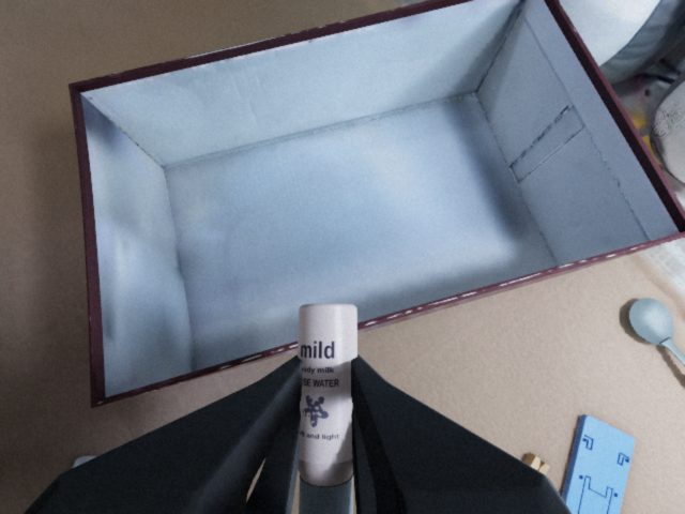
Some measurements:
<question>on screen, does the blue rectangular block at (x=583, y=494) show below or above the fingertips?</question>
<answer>In the image, the blue rectangular block at (x=583, y=494) is below the fingertips.</answer>
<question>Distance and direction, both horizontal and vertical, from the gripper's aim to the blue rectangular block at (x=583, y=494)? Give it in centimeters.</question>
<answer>Roughly 17.4 cm to the right and 15.2 cm down.</answer>
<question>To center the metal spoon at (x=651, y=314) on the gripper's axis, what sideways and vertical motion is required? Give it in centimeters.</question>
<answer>The sideways and vertical offset from the gripper's axis to the metal spoon at (x=651, y=314) is 25.5 cm to the right and 4.7 cm down.</answer>
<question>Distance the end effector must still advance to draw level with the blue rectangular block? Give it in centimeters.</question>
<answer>7.4 cm in the pointing direction.</answer>
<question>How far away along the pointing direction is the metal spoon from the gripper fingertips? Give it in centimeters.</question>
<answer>Around 14.1 cm to go.</answer>
